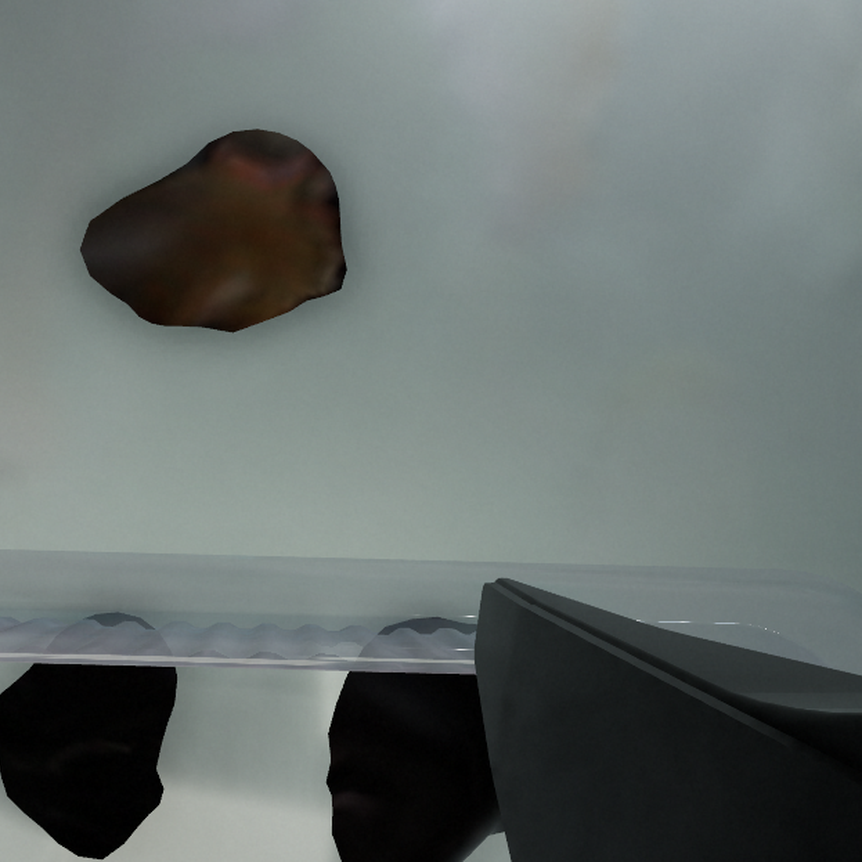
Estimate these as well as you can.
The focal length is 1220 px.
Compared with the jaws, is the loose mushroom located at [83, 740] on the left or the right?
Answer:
left
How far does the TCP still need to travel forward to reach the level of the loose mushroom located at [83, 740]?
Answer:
2.8 centimetres
